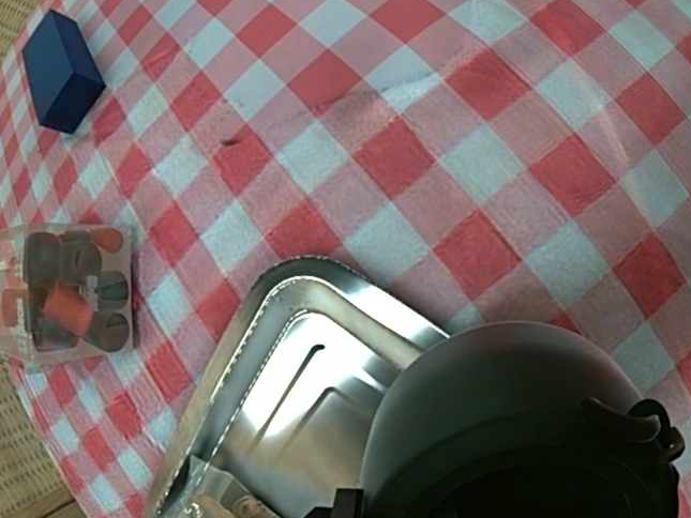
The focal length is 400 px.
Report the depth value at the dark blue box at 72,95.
23.7 centimeters.
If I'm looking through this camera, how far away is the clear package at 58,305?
17.9 centimeters.
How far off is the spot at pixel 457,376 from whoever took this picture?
8.7 centimeters.
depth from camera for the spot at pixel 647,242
14.9 centimeters.
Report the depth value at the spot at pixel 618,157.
15.5 centimeters.
